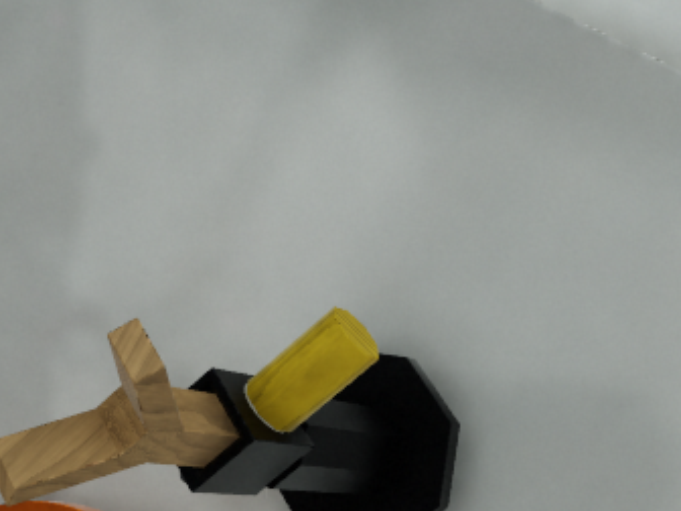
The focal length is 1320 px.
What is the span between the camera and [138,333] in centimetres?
24.7

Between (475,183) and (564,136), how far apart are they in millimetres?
26

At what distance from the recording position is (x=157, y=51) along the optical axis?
420 mm

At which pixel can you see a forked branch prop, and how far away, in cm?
(53, 451), 25.9 cm

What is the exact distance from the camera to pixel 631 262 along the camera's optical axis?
33.6 cm

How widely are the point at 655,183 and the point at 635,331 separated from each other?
0.122 ft

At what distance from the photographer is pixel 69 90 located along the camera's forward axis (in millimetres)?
436

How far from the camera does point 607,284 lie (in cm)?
33.8

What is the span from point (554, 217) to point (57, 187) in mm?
171

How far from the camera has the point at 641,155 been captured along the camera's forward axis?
340mm

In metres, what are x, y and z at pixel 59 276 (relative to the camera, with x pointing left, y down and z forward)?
(0.092, 0.007, 0.423)

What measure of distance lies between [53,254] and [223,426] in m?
0.16

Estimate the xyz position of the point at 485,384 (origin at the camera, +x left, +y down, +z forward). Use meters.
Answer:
(-0.037, 0.033, 0.348)

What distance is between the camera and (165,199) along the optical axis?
16.08 inches

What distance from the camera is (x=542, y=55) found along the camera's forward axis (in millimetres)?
357

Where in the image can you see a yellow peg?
[351, 349]
